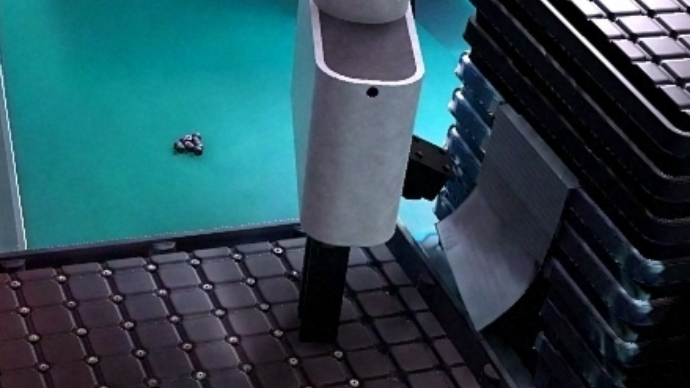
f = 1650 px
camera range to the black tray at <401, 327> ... 89 cm.
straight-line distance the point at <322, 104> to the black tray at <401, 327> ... 20 cm.
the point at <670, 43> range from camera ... 84 cm.
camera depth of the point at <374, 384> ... 85 cm.
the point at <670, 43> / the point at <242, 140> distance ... 36 cm.
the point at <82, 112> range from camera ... 111 cm.
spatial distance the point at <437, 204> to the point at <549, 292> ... 14 cm.
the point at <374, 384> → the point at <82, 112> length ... 36 cm.
